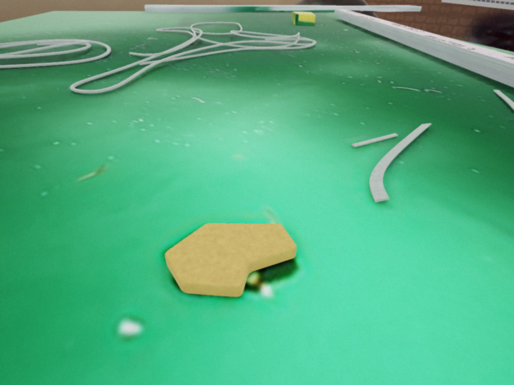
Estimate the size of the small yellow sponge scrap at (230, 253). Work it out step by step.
True size ≈ 5.4 cm
Endpoints: (180, 289), (274, 223)
Apparent size = √((274 - 180)² + (289 - 223)²) = 115 px
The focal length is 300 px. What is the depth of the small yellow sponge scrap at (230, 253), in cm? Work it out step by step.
Depth = focal length · true size / apparent size = 300 · 5.4 / 115 = 14.1 cm
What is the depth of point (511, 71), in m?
0.37
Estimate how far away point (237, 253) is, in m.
0.14
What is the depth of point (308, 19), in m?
0.92
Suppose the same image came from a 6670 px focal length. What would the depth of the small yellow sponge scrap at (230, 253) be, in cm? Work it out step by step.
Depth = focal length · true size / apparent size = 6670 · 5.4 / 115 = 313.2 cm
